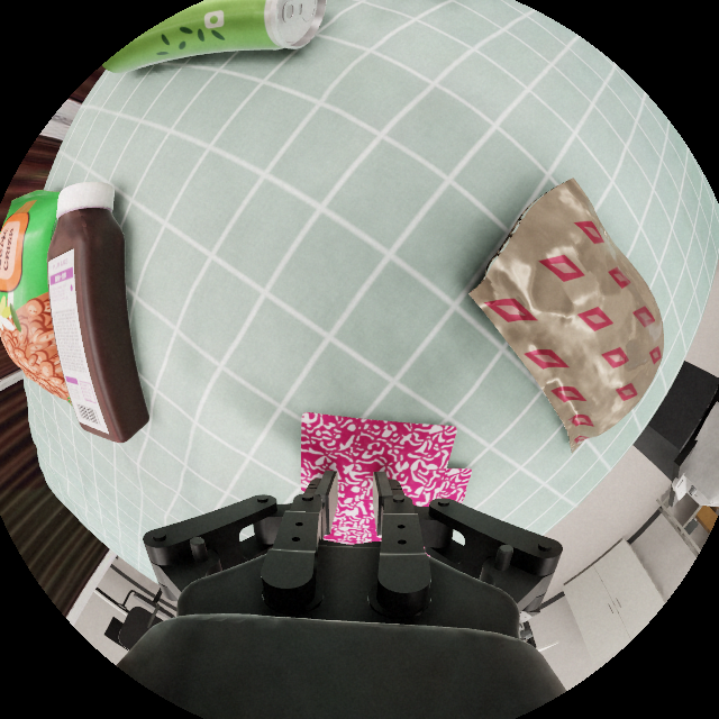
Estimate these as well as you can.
Input: Camera distance of the shiny patterned pouch near column 585, row 298?
Output: I'd say 8.6 cm.
Input: Quick one: depth of the dark brown bottle near column 78, row 275?
Output: Its depth is about 8.1 cm.
Input: For this image, determine the depth of pixel column 174, row 221.
Output: The depth is 10.9 cm.
Input: checking depth order, pixel column 249, row 301 or pixel column 338, row 485 nearer the camera?
Output: pixel column 249, row 301
Input: Looking at this photo, what's the depth of pixel column 151, row 264?
Output: Somewhere near 11.6 cm.
